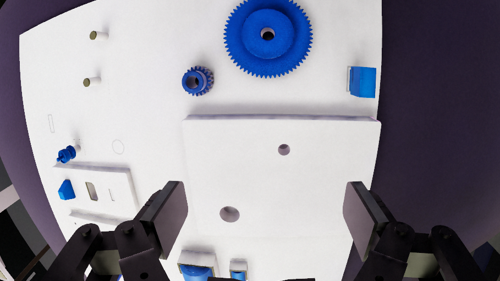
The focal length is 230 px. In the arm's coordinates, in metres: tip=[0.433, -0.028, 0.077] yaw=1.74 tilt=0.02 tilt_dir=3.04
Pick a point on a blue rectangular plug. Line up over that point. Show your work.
Blue rectangular plug: pixel (364, 86)
Going straight down, the gripper lands at: (265, 156)
Offset right in the picture ≈ 0.066 m
Offset up in the picture ≈ 0.054 m
Picture right, in the arm's axes = (cos(yaw), sin(yaw)) = (cos(1.74), sin(1.74)) = (-0.168, 0.986)
Picture up, in the arm's axes = (-sin(yaw), cos(yaw)) = (-0.986, -0.168)
Move = offset right * picture right + offset up * picture up = 0.066 * (-0.168, 0.986) + 0.054 * (-0.986, -0.168) = (-0.064, 0.056) m
New position = tip + move = (0.433, -0.028) + (-0.064, 0.056) = (0.369, 0.028) m
Length of the move = sqrt((-0.064)^2 + 0.056^2) = 0.085 m
Lined up already (within 0.02 m)? 0.085 >= 0.02, so no
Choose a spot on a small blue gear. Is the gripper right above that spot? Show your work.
Small blue gear: pixel (187, 78)
Going straight down, the gripper lands at: (265, 156)
Offset right in the picture ≈ -0.053 m
Offset up in the picture ≈ 0.059 m
Picture right, in the arm's axes = (cos(yaw), sin(yaw)) = (cos(1.74), sin(1.74)) = (-0.168, 0.986)
Picture up, in the arm's axes = (-sin(yaw), cos(yaw)) = (-0.986, -0.168)
Move = offset right * picture right + offset up * picture up = -0.053 * (-0.168, 0.986) + 0.059 * (-0.986, -0.168) = (-0.049, -0.062) m
New position = tip + move = (0.433, -0.028) + (-0.049, -0.062) = (0.384, -0.090) m
Length of the move = sqrt((-0.049)^2 + (-0.062)^2) = 0.079 m
Lined up (within 0.02 m)? 0.079 >= 0.02, so no
